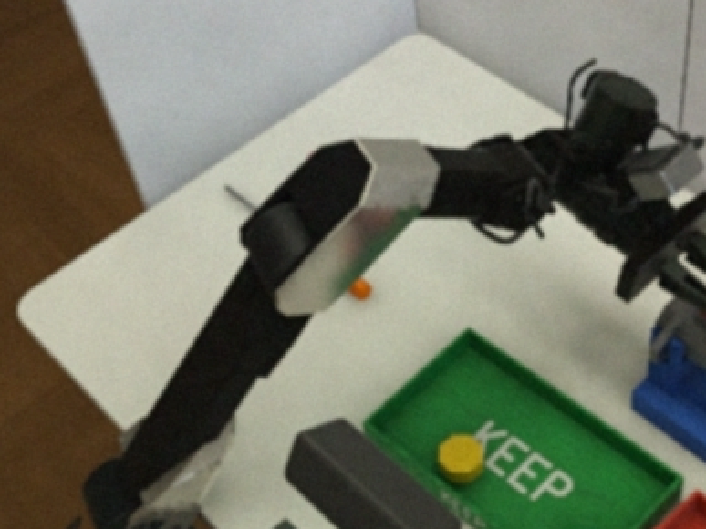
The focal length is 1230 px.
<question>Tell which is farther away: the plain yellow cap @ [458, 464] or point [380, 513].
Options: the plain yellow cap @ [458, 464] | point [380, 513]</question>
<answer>the plain yellow cap @ [458, 464]</answer>
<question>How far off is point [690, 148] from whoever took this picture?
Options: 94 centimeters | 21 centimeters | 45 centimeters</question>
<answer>94 centimeters</answer>
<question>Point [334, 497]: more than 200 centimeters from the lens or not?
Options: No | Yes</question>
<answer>No</answer>
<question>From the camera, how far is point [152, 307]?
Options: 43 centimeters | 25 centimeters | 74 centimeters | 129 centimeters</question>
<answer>129 centimeters</answer>
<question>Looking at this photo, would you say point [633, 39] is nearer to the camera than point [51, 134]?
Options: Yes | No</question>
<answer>Yes</answer>
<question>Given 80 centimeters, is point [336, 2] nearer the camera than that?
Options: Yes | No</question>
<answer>No</answer>
